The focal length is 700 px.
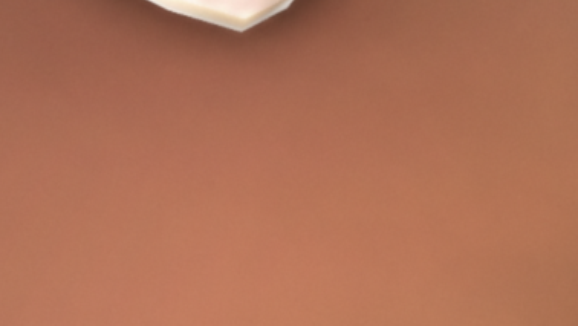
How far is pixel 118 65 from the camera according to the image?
91 mm

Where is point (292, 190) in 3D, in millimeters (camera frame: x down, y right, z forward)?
(3, 0, 85)

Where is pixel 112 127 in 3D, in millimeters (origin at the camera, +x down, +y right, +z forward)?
(-4, -22, 87)

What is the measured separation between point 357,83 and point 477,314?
0.03 metres

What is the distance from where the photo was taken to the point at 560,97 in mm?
98

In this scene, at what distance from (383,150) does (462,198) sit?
1.1 centimetres

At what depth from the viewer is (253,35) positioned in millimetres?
96

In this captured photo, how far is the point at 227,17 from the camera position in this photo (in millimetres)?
89

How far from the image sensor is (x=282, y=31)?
0.319ft

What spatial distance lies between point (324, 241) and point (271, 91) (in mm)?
22

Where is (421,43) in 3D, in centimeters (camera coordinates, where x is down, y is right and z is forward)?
(-1.7, 1.9, 9.9)

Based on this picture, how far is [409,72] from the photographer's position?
0.317ft

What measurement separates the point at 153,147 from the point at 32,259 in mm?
19

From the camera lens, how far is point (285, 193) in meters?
0.09

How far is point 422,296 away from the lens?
0.08 meters

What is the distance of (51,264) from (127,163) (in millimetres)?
15

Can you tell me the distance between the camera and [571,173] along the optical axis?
0.09 m
